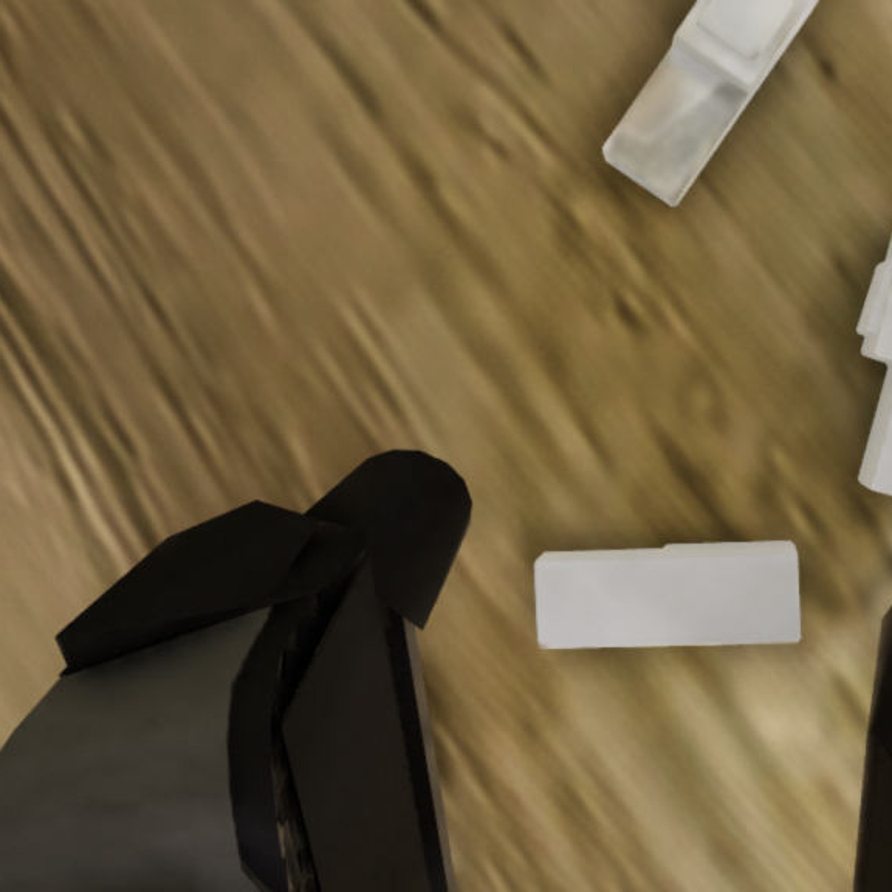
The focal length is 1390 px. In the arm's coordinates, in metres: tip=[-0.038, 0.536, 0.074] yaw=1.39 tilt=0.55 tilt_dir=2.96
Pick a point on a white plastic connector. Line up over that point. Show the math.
White plastic connector: at (586, 617)
Spot straight below the gripper: (670, 629)
Error right in the picture ≈ -0.008 m
Error up in the picture ≈ 0.002 m
Picture right, in the arm's axes = (cos(yaw), sin(yaw)) = (cos(1.39), sin(1.39)) = (0.180, 0.984)
Picture up, in the arm's axes = (-sin(yaw), cos(yaw)) = (-0.984, 0.180)
Move = error right * picture right + error up * picture up = -0.008 * (0.180, 0.984) + 0.002 * (-0.984, 0.180) = (-0.003, -0.008) m
Target = tip + move = (-0.038, 0.536) + (-0.003, -0.008) = (-0.041, 0.528) m
Distance to move = sqrt((-0.003)^2 + (-0.008)^2) = 0.009 m
Lined up before the move (within 0.02 m)? 0.009 < 0.02, so yes
